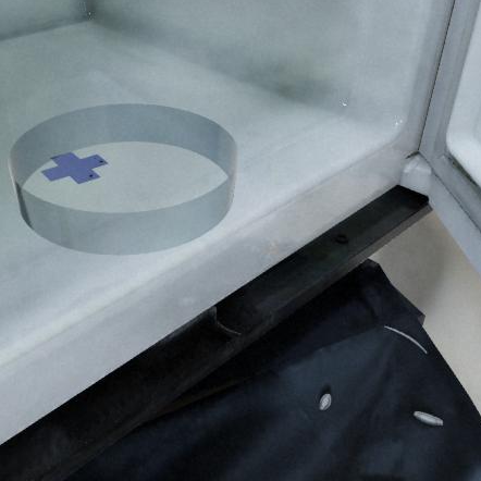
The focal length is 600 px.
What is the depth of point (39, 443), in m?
0.21
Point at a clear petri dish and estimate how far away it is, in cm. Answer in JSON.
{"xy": [81, 188], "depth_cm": 25.1}
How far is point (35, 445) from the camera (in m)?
0.21
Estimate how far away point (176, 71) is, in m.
0.37
